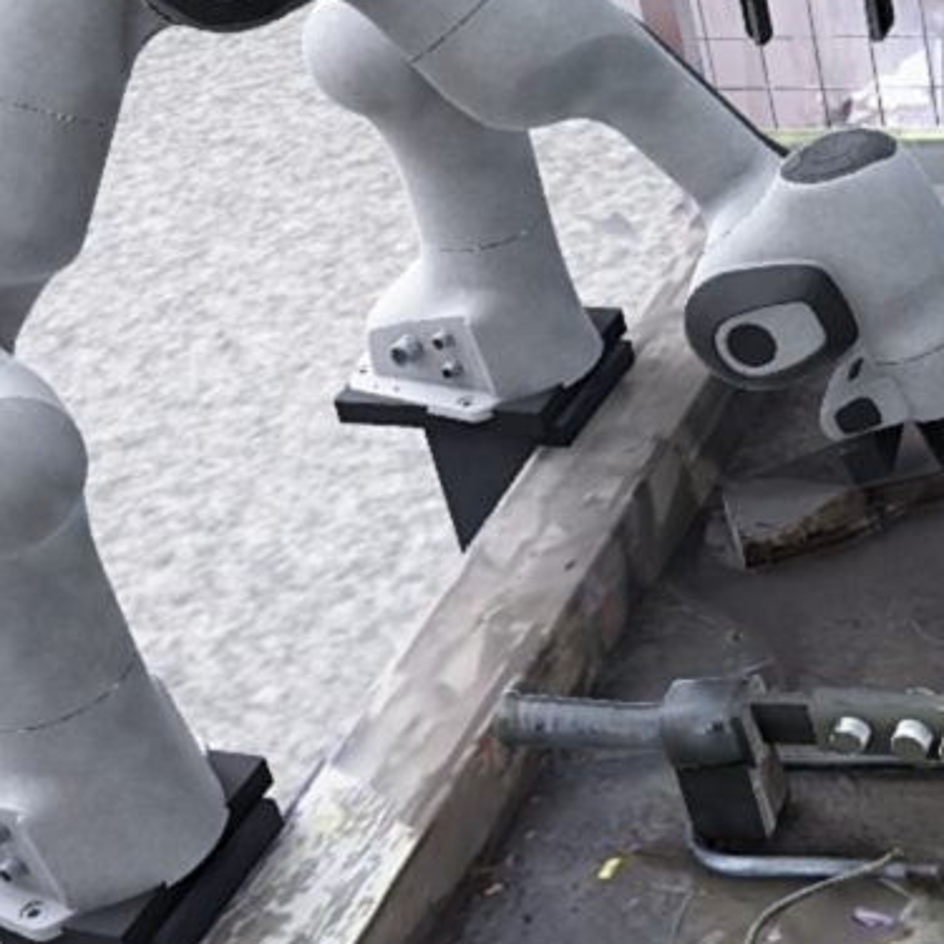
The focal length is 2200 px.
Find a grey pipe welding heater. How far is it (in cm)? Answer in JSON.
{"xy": [736, 726], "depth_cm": 143.5}
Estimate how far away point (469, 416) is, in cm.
183.4
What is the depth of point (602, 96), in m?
1.34
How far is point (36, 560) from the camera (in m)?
1.26
